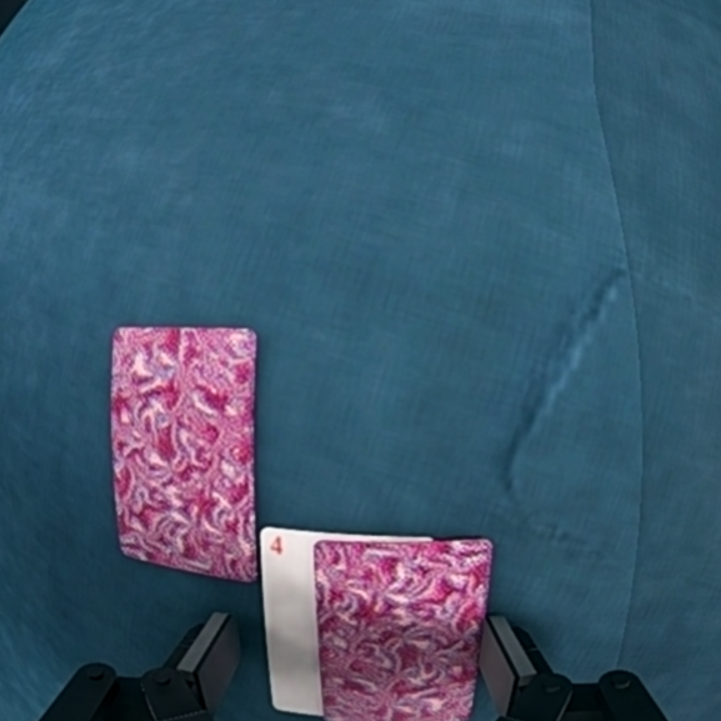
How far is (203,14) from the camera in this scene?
0.14 m

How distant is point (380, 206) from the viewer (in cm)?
12.8

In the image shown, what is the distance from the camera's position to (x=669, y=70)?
0.396ft

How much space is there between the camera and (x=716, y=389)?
0.12 m

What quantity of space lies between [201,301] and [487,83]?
0.13 m

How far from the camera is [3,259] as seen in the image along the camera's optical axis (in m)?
0.14

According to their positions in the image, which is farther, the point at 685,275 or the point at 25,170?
the point at 25,170

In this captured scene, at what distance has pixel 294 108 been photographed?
0.431ft

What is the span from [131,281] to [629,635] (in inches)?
9.36

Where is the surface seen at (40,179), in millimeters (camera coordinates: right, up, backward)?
(-152, 84, -140)

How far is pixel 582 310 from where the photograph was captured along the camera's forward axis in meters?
0.12

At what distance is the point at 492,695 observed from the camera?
95mm

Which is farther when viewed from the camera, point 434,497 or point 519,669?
point 434,497

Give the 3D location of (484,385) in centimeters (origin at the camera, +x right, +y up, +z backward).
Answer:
(3.8, -0.8, -12.3)

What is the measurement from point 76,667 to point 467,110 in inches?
12.04

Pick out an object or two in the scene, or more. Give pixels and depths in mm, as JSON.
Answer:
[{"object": "pink patterned rectangle", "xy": [188, 394], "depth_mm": 128}, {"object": "pink card", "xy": [379, 612], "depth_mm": 118}]

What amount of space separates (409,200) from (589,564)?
0.14 metres

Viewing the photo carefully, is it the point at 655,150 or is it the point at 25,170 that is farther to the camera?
the point at 25,170
